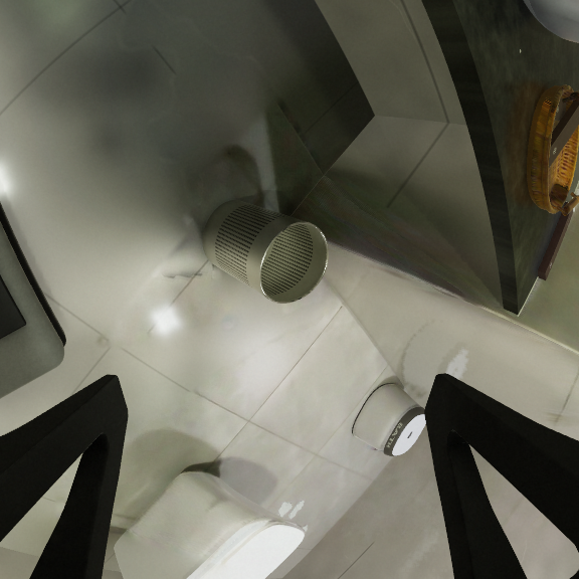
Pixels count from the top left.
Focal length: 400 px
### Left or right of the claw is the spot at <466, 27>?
Right

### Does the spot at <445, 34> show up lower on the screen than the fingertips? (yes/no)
No

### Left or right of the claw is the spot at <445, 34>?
Right

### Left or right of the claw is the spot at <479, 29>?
Right

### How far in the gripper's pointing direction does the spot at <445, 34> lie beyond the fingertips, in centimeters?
33 centimeters

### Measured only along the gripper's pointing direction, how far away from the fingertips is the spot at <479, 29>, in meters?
0.33 meters

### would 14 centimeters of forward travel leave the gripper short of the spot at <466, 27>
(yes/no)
Yes

